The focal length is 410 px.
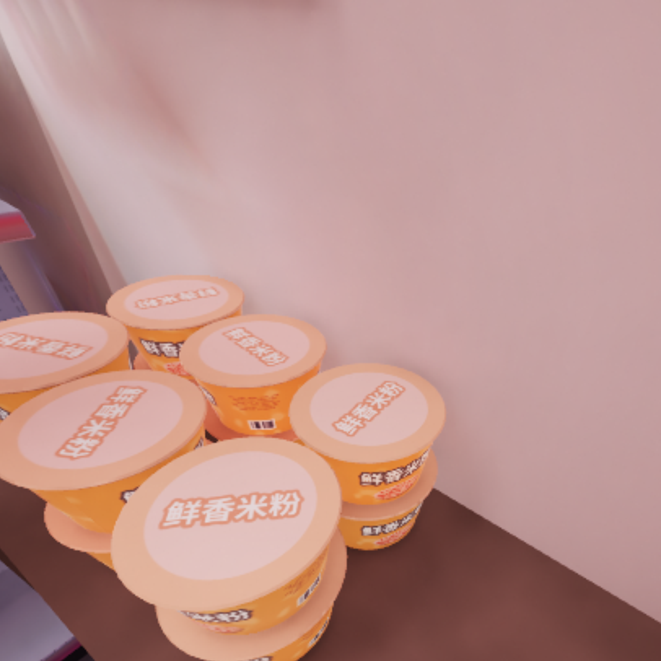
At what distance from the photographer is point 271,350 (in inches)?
18.94

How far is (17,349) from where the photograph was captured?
1.622 feet

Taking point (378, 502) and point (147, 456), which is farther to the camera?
point (378, 502)

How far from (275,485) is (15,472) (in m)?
0.179

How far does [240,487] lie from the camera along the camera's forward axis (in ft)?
1.030

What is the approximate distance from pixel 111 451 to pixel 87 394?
0.279 ft

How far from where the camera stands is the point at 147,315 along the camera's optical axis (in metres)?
0.555

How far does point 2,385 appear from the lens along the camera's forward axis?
442 mm

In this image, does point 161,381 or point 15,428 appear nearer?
point 15,428

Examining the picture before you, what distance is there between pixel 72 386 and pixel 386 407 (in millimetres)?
276

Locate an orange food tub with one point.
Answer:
[15, 355]

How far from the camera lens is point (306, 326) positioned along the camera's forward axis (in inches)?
20.76

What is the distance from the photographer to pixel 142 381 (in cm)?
43.9

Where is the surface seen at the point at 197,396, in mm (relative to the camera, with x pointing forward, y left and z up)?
(415, 118, -69)

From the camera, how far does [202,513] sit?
11.66 inches

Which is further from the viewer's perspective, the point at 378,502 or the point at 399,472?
the point at 378,502

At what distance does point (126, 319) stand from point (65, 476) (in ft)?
0.771

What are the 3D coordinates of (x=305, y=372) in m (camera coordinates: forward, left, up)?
(0.446, 0.026, -0.050)
